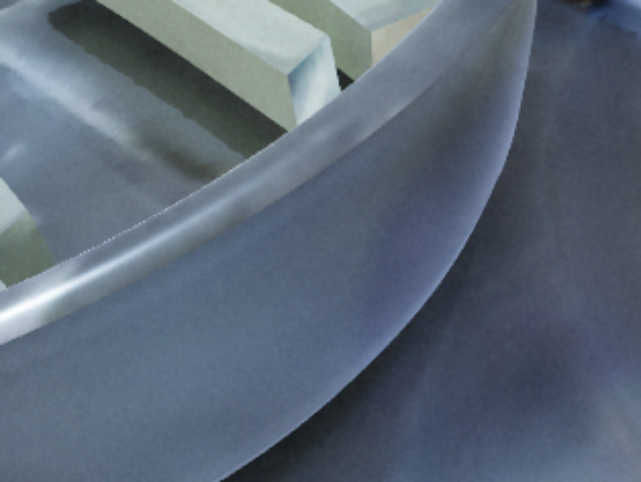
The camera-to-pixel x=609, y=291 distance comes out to 0.332 meters.
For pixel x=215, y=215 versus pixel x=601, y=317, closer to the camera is pixel x=215, y=215.
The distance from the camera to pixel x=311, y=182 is 0.268 meters.
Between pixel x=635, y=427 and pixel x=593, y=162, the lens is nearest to pixel x=635, y=427.
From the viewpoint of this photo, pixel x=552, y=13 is 0.393 meters away.
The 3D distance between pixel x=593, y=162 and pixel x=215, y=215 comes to 0.122 meters.
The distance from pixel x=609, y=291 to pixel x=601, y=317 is 0.006 meters.
